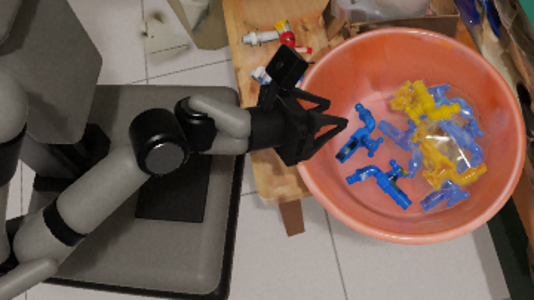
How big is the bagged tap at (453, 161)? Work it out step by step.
Actual span ≈ 10.4 cm
Edges: (413, 167), (477, 159)
Apparent span = √((477 − 413)² + (167 − 159)²) = 64 px
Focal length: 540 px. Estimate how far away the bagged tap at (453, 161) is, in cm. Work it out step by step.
Distance = focal length × actual span / apparent span = 540 × 10.4 / 64 = 87.8 cm
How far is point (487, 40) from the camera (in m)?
0.925
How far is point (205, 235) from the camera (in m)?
1.073
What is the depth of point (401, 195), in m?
0.874
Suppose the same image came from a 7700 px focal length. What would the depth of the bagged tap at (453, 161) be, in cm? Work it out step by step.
Distance = focal length × actual span / apparent span = 7700 × 10.4 / 64 = 1251.2 cm
